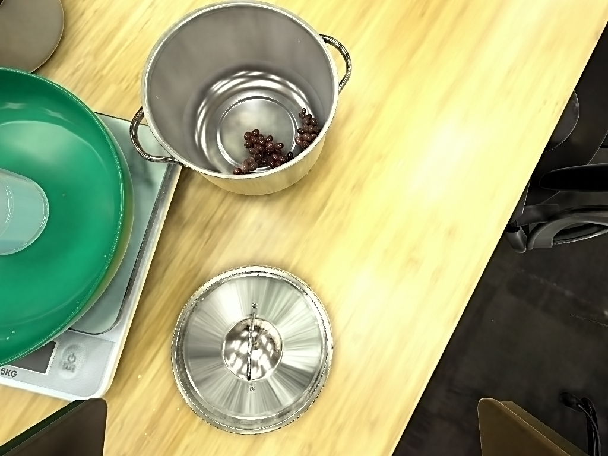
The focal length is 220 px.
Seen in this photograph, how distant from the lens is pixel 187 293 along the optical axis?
17.2cm

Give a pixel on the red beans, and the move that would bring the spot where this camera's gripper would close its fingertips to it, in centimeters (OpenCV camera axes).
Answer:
[301, 116], offset (0.1, -14.2, 11.9)

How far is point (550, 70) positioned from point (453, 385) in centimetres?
116.9

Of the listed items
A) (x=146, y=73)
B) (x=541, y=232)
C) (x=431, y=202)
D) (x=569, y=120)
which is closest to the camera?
(x=146, y=73)

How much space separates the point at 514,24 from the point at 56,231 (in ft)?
1.38

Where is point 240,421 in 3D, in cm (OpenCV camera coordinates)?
(-4.7, 14.3, 16.1)

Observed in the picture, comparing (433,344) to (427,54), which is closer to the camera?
(433,344)

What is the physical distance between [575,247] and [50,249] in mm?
1669

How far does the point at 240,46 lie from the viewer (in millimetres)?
167

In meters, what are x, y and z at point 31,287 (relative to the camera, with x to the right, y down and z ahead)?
(-0.180, 0.040, 0.144)

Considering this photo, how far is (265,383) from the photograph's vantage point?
0.16 metres

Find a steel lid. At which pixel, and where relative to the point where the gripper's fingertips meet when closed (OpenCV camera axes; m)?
(288, 371), offset (-0.009, 0.057, 0.103)

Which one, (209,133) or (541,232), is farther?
(541,232)

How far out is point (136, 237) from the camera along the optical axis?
0.496 ft

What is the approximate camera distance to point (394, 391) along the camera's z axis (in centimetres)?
16.8

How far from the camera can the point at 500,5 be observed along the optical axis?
20.8 cm

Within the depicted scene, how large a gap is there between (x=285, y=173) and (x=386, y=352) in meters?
0.16

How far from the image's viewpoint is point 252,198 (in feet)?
0.60

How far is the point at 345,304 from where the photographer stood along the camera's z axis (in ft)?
0.57
